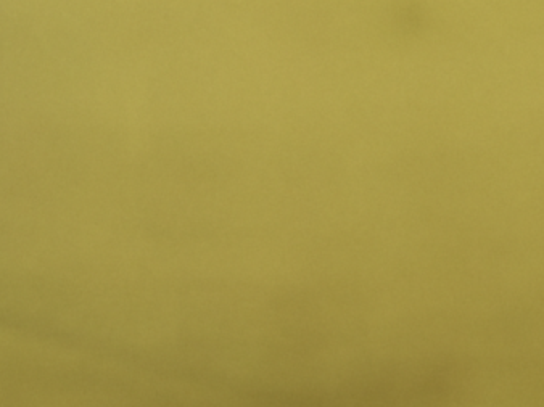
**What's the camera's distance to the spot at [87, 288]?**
8.8 centimetres

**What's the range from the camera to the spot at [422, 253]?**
8.7 centimetres

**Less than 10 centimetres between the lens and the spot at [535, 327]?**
yep

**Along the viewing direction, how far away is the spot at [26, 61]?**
9.0 centimetres

